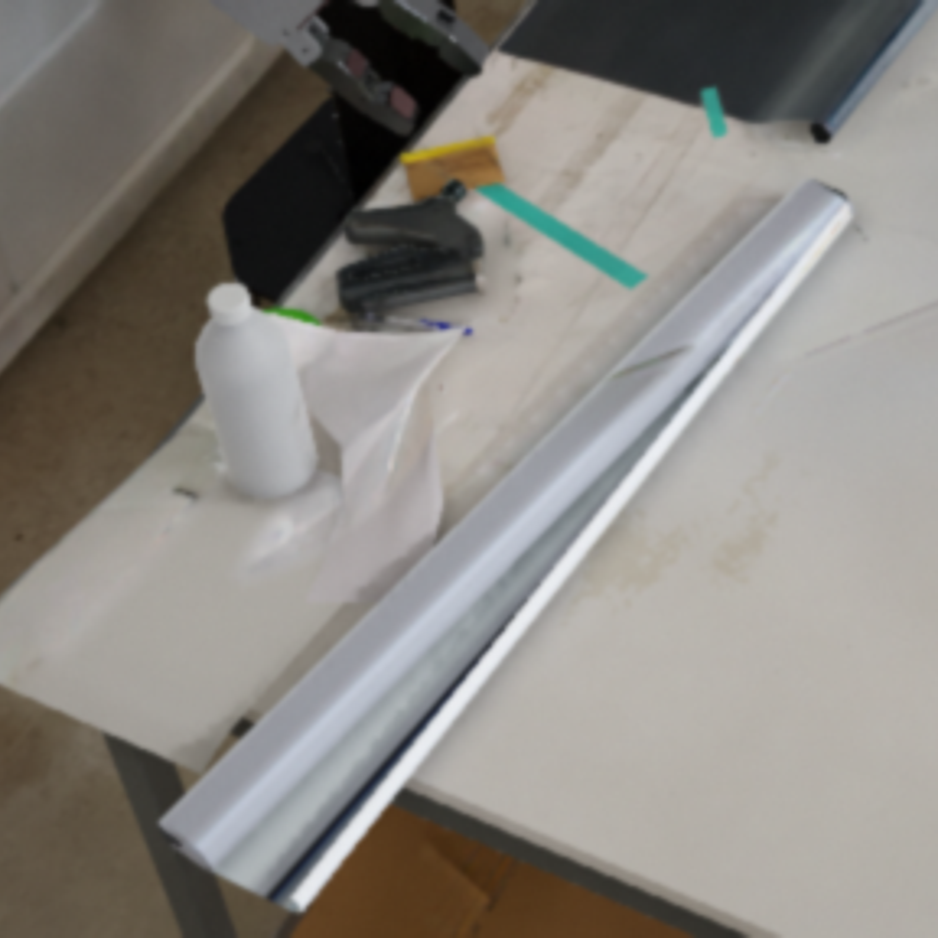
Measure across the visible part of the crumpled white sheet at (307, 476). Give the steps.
Real size ≈ 51.4 cm
Endpoints: (75, 717), (450, 329)
Size in the image = √((450 - 75)² + (717 - 329)²) = 540 px
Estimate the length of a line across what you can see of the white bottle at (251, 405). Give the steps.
Real size ≈ 8.5 cm
Endpoints: (212, 417), (302, 391)
Size in the image = √((302 - 212)² + (417 - 391)²) = 94 px
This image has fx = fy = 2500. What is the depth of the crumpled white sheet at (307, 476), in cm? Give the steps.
Distance from the camera = focal length × real size / size in the image = 2500 × 51.4 / 540 = 238.0 cm
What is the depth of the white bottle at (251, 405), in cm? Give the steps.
Distance from the camera = focal length × real size / size in the image = 2500 × 8.5 / 94 = 226.1 cm
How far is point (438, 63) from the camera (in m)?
3.395
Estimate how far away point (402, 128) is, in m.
2.590
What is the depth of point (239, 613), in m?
2.258
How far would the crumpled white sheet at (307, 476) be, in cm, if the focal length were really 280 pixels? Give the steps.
Distance from the camera = focal length × real size / size in the image = 280 × 51.4 / 540 = 26.7 cm
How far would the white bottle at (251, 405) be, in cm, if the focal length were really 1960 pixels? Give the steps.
Distance from the camera = focal length × real size / size in the image = 1960 × 8.5 / 94 = 177.2 cm
